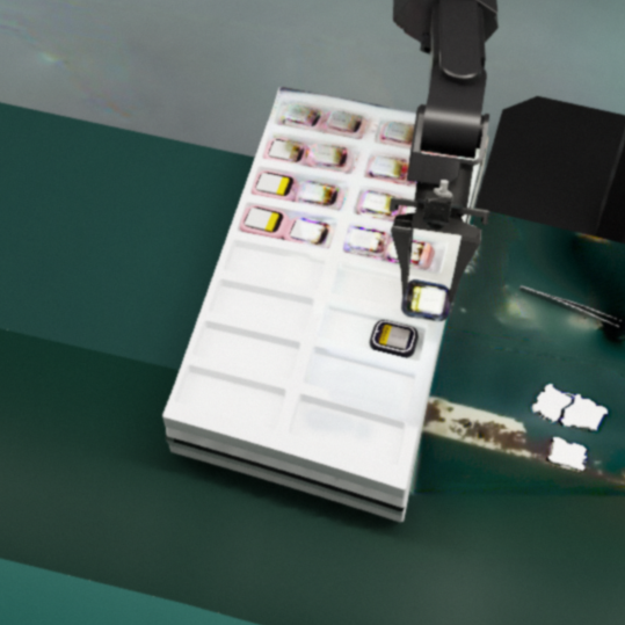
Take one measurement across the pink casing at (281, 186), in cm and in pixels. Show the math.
Actual size ≈ 5.3 cm
Endpoints: (254, 181), (297, 189)
Size in the image = sqrt((297 - 254)^2 + (189 - 181)^2) = 44 px
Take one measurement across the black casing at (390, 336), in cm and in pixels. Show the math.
Actual size ≈ 5.0 cm
Endpoints: (372, 332), (417, 344)
Size in the image = sqrt((417 - 372)^2 + (344 - 332)^2) = 47 px
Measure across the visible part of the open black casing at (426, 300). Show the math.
Actual size ≈ 5.2 cm
Endpoints: (402, 296), (451, 304)
Size in the image = sqrt((451 - 402)^2 + (304 - 296)^2) = 50 px
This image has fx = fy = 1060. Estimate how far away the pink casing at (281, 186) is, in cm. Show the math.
Depth = focal length * actual size / size in the image = 1060 * 5.3 / 44 = 127.7 cm
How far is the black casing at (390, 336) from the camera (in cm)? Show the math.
Depth = focal length * actual size / size in the image = 1060 * 5.0 / 47 = 112.8 cm
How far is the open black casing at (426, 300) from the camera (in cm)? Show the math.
Depth = focal length * actual size / size in the image = 1060 * 5.2 / 50 = 110.2 cm
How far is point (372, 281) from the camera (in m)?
1.19
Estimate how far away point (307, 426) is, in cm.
107.9
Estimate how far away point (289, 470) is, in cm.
107.3
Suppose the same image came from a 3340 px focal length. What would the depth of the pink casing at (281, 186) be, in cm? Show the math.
Depth = focal length * actual size / size in the image = 3340 * 5.3 / 44 = 402.3 cm
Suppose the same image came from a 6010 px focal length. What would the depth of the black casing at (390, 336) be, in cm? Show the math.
Depth = focal length * actual size / size in the image = 6010 * 5.0 / 47 = 639.4 cm
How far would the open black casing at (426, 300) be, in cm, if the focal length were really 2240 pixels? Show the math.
Depth = focal length * actual size / size in the image = 2240 * 5.2 / 50 = 233.0 cm
